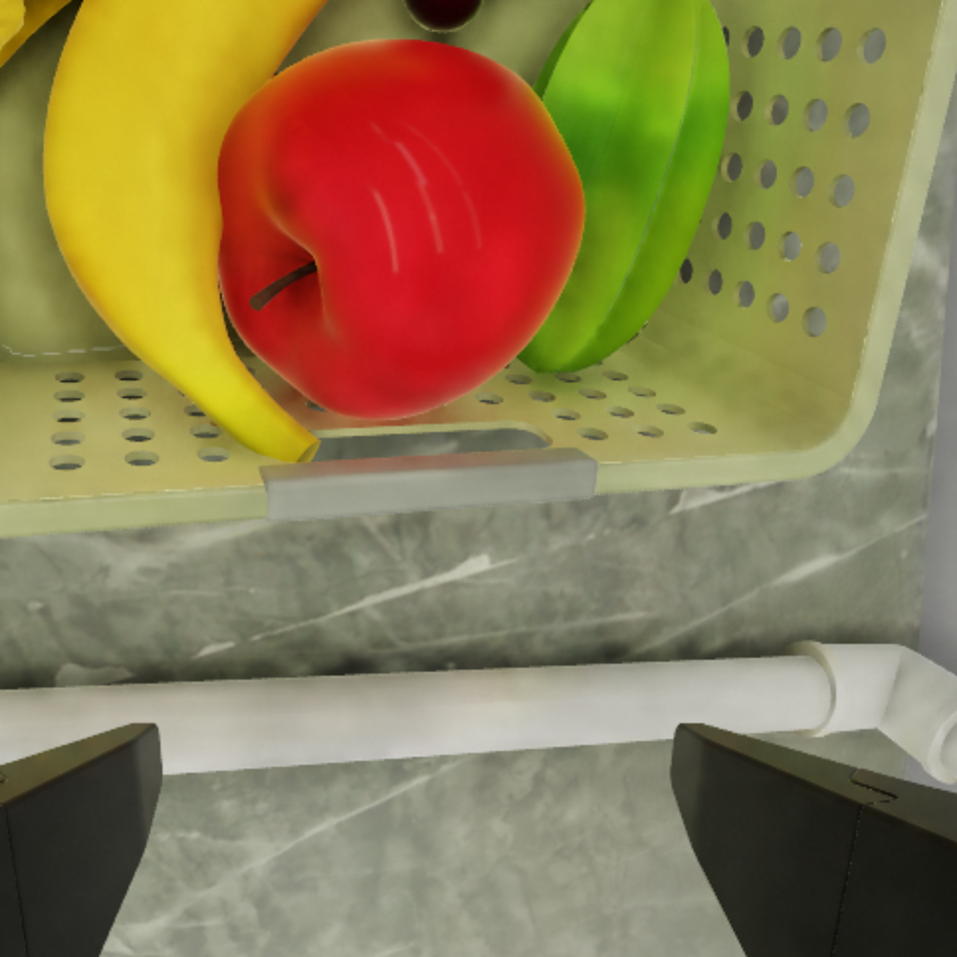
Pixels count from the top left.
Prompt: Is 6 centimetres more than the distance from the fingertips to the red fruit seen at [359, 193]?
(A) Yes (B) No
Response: B

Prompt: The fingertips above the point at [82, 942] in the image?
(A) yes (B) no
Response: A

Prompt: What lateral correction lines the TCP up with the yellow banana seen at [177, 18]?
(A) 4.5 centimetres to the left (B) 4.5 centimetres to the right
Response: A

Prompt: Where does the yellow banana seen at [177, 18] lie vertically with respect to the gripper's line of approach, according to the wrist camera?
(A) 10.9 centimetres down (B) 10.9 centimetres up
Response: B

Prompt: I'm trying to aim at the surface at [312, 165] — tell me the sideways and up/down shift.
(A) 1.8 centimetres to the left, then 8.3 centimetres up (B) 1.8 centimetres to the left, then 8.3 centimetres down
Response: A

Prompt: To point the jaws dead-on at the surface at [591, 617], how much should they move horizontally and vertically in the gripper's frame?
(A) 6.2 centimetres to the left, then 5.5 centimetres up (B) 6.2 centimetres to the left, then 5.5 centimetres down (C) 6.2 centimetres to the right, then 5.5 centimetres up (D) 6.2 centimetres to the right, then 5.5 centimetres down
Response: D

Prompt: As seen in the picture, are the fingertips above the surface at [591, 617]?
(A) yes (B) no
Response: B

